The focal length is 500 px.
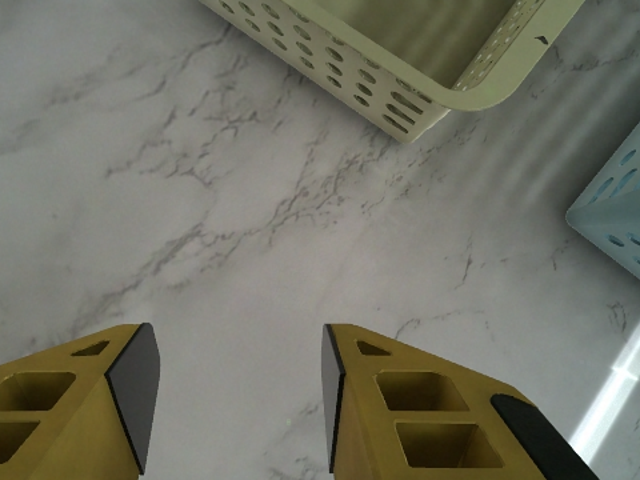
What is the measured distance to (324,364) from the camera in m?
0.100

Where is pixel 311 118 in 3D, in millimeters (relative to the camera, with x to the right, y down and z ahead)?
(-5, -60, 245)

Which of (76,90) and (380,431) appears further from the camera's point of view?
(76,90)

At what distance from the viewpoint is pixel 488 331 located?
24.0 centimetres

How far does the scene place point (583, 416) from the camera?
0.782 ft

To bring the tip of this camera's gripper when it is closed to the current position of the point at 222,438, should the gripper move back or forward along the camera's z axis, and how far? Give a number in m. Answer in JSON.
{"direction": "forward", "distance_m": 0.129}

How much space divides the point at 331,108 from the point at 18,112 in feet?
0.521

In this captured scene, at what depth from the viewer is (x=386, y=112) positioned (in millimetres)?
214

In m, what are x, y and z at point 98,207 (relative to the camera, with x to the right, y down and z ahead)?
(-0.111, -0.016, 0.241)

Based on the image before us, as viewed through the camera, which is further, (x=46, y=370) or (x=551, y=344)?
(x=551, y=344)

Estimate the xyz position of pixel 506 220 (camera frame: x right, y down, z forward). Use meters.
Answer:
(0.088, -0.009, 0.243)

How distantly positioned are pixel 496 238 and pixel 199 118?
15.5 centimetres

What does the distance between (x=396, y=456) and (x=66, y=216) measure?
228 mm

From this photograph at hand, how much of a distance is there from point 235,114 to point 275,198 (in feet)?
0.153

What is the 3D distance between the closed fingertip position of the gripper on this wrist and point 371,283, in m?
0.140

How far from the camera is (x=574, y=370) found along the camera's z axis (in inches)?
9.43

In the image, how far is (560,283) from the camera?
0.242 meters

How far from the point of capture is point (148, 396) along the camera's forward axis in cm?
9.7

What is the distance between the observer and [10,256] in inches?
9.41

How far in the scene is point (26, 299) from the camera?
0.781ft

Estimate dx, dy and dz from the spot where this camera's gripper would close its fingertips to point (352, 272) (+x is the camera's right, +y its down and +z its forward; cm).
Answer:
(3.2, -0.4, 13.4)

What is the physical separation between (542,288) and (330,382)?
18.1 centimetres

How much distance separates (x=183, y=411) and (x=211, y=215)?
95 millimetres

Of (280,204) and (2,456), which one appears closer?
(2,456)

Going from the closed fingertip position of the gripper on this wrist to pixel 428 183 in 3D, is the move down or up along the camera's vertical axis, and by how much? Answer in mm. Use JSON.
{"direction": "up", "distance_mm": 47}
